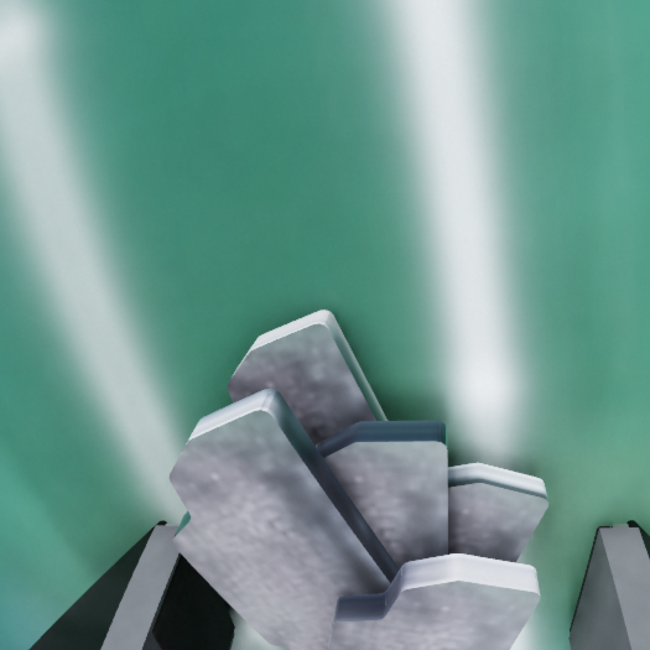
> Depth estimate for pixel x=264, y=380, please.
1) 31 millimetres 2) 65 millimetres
2
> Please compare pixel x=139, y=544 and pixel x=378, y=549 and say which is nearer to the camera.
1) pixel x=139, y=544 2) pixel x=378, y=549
2
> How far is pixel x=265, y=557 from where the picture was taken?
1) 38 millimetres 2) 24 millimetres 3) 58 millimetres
3
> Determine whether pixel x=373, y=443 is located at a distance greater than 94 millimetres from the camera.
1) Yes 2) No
2
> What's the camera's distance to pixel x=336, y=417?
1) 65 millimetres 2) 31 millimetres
1
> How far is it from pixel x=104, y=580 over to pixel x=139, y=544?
8 millimetres.
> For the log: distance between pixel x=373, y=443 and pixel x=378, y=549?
13 millimetres.
